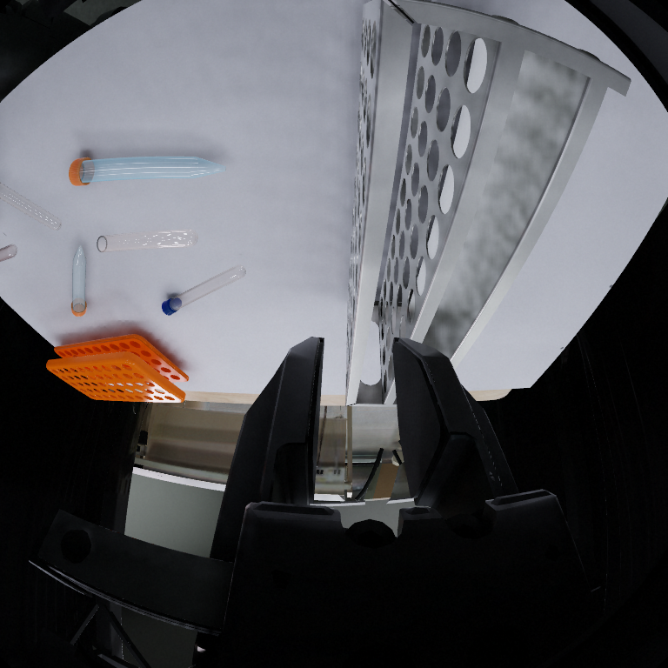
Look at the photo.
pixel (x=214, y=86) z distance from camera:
5 inches
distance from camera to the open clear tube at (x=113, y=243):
9 inches
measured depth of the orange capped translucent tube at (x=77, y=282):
10 inches
